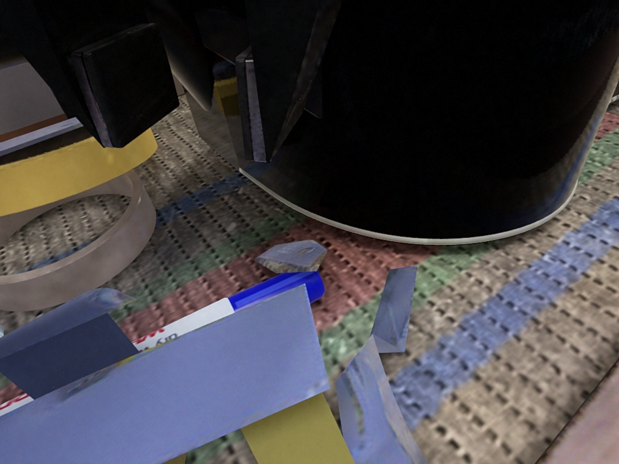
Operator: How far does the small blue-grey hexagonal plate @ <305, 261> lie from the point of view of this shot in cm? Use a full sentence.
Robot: In camera coordinates, the small blue-grey hexagonal plate @ <305, 261> has a depth of 13.4 centimeters.
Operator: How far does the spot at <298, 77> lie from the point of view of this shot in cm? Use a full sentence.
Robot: In camera coordinates, the spot at <298, 77> has a depth of 7.0 centimeters.
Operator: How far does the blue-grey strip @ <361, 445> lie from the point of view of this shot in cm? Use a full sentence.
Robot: In camera coordinates, the blue-grey strip @ <361, 445> has a depth of 8.4 centimeters.
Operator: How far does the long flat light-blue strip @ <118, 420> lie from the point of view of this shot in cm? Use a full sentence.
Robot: In camera coordinates, the long flat light-blue strip @ <118, 420> has a depth of 7.1 centimeters.
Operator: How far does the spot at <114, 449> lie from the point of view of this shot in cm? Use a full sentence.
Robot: In camera coordinates, the spot at <114, 449> has a depth of 6.5 centimeters.
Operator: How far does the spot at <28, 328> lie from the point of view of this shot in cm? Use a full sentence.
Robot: In camera coordinates, the spot at <28, 328> has a depth of 8.4 centimeters.
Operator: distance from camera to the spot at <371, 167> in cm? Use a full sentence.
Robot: Seen from the camera, the spot at <371, 167> lies at a depth of 13.0 centimeters.
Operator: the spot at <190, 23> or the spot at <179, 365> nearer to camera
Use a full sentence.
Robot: The spot at <190, 23> and the spot at <179, 365> differ in depth, and the closer of them is the spot at <179, 365>.
